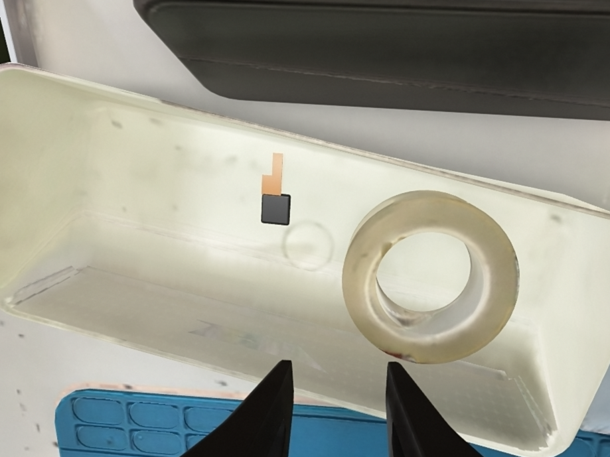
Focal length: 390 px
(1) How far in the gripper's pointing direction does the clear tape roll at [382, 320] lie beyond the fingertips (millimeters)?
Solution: 37 millimeters or so.
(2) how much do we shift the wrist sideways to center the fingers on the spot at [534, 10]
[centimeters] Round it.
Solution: My estimate is 4 centimeters right.
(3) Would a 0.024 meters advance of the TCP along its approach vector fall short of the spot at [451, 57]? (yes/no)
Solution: yes
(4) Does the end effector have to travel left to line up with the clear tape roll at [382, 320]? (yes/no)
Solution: no
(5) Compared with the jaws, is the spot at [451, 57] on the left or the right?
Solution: That's right.
